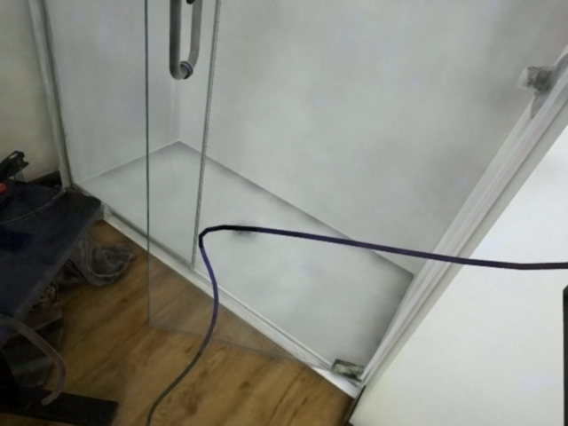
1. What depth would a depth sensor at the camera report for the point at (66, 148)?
166.1 centimetres.
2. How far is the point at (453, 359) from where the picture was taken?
83.5 centimetres.
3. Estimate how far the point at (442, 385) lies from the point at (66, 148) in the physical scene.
165.2 centimetres.
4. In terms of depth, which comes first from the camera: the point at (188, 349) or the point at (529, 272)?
The point at (529, 272).
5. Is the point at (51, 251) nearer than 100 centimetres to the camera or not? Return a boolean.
True
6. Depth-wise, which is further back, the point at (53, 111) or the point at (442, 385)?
The point at (53, 111).
